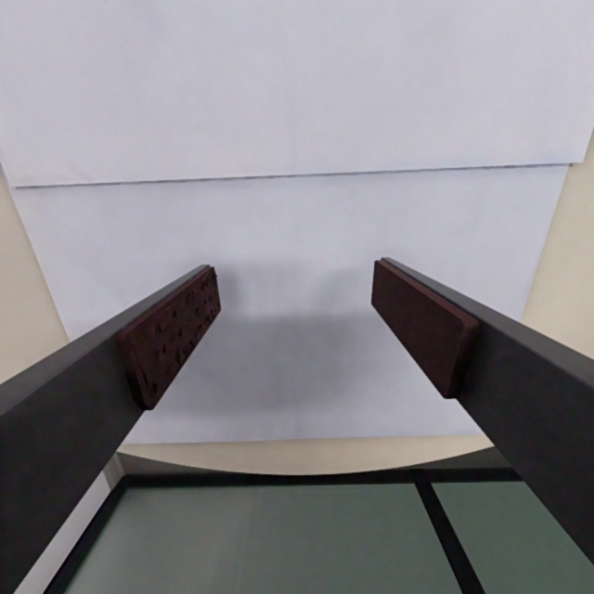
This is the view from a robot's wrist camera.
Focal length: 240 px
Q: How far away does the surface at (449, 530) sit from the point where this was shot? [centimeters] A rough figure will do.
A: about 96 cm
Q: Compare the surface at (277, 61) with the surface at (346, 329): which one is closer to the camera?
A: the surface at (277, 61)
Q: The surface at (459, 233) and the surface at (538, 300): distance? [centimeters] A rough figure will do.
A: about 7 cm
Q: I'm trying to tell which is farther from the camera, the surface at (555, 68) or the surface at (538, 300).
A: the surface at (538, 300)
